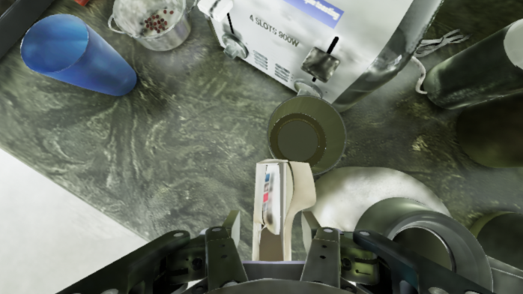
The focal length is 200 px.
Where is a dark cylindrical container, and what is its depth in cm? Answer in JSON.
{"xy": [451, 79], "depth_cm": 31.8}
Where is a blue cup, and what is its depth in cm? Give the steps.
Pixel: (50, 52)
Opposite edges: (71, 83), (91, 27)
Span in pixels = √((91 − 71)² + (83 − 27)²) = 59 px
Real span ≈ 8.0 cm
Distance = focal length × real span / span in pixels = 200 × 8.0 / 59 = 27.1 cm
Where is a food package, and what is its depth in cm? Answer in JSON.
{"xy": [273, 181], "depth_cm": 16.7}
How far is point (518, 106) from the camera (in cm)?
27.2
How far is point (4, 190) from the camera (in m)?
1.150
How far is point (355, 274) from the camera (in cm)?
10.1
